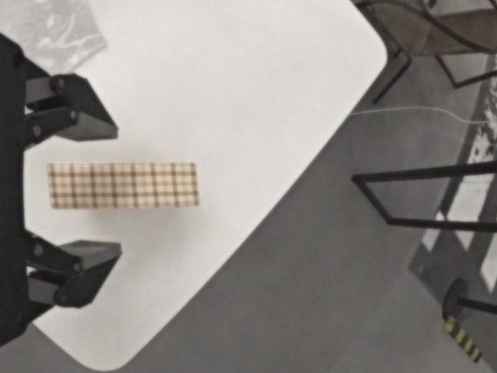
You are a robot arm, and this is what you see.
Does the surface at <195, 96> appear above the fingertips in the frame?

yes

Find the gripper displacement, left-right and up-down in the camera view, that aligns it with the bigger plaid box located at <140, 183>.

right 0.7 centimeters, then up 0.5 centimeters

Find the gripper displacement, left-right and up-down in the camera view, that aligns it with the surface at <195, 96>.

right 1.4 centimeters, then up 9.9 centimeters

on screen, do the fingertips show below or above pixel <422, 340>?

above

